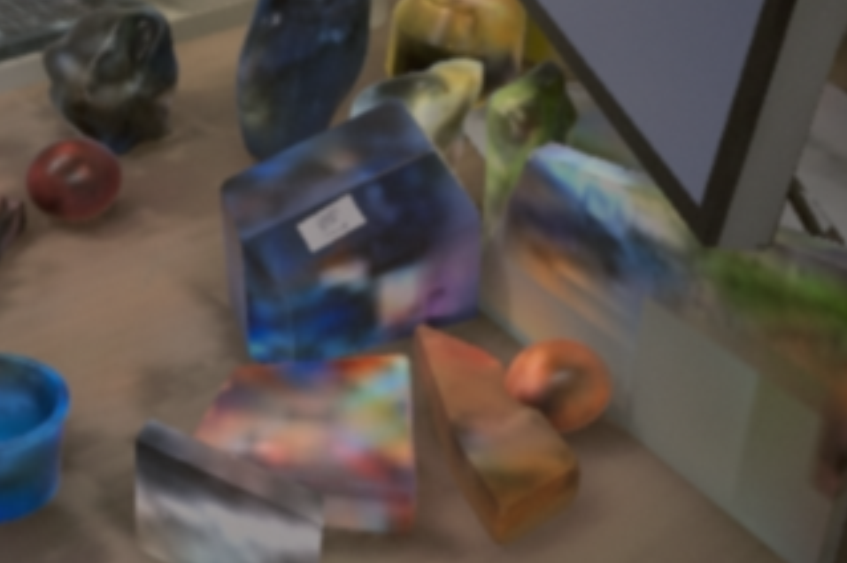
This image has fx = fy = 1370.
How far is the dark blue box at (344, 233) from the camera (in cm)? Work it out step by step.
True size: about 12.4 cm
Edges: (226, 268), (469, 198)
Size in pixels = sqrt((469 - 226)^2 + (268 - 198)^2) = 253 px
Distance from the camera = focal length * true size / size in pixels = 1370 * 12.4 / 253 = 67.1 cm
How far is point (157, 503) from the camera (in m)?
0.535
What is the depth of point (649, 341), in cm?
59.0
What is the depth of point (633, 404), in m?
0.611
